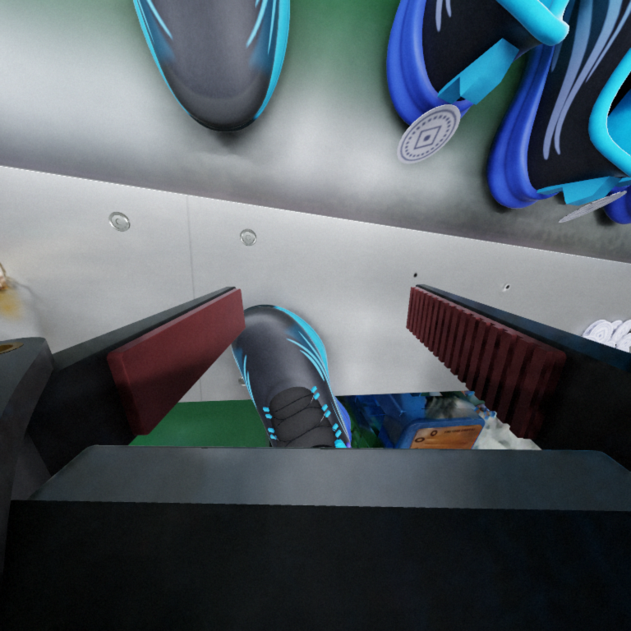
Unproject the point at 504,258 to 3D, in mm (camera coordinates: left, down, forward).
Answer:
(-252, -76, 292)

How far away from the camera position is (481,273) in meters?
0.29

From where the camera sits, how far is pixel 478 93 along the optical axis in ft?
0.49

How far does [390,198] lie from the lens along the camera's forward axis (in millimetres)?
236

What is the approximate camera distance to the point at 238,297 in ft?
0.35

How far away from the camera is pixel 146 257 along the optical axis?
211mm

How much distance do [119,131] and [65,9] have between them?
67 mm

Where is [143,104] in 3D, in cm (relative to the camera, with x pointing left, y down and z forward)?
(13.5, -16.5, 17.2)

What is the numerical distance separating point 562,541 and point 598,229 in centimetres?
49.6

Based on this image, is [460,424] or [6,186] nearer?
[6,186]

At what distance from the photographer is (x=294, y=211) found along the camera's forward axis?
0.726 feet

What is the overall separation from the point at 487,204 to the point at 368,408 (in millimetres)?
1056

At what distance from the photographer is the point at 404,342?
31.2 centimetres

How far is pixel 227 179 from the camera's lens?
201 mm

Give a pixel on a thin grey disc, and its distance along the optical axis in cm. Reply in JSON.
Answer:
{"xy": [587, 208], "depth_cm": 25.2}

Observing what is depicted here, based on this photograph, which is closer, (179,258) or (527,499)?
(527,499)

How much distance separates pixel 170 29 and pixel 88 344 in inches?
7.69

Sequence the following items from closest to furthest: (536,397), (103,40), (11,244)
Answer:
(536,397)
(103,40)
(11,244)
